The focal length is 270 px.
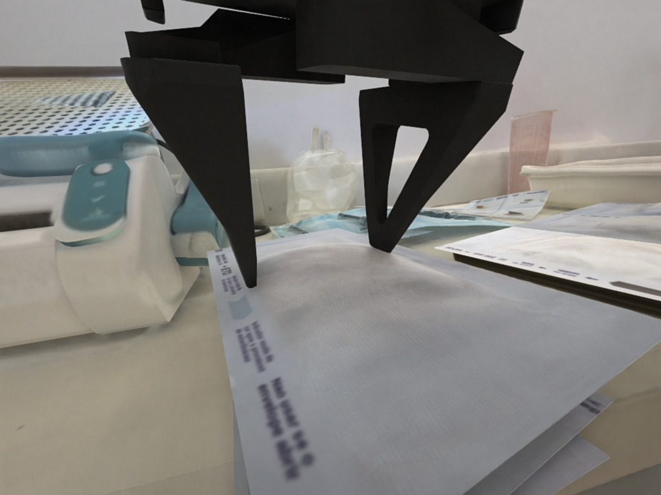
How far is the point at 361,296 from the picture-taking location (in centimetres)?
8.4

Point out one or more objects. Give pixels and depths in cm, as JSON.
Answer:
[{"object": "translucent bag", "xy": [335, 187], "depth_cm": 50.0}, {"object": "gauze pouch", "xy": [600, 225], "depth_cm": 23.4}, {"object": "perforated metal tray", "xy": [60, 73], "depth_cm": 31.8}, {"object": "small white pouch", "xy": [518, 210], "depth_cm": 41.8}]

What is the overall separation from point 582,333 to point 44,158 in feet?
0.838

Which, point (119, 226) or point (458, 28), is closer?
point (458, 28)

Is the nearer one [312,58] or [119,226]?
[312,58]

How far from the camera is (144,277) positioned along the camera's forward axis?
14.6 cm

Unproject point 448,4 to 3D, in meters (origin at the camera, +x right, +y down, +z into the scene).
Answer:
(0.031, -0.063, 0.071)

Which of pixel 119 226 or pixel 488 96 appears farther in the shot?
pixel 119 226

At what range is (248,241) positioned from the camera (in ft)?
0.290

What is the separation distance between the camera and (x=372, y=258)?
0.114 m

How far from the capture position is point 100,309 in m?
0.147

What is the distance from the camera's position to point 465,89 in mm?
87

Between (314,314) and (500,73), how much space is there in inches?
3.70

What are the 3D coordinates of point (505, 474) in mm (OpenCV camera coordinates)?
(40, 52, 63)

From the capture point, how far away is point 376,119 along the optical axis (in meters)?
0.127

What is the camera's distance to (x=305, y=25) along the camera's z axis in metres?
0.066

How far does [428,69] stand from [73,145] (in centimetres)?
19.7

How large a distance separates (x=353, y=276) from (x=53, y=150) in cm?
19.1
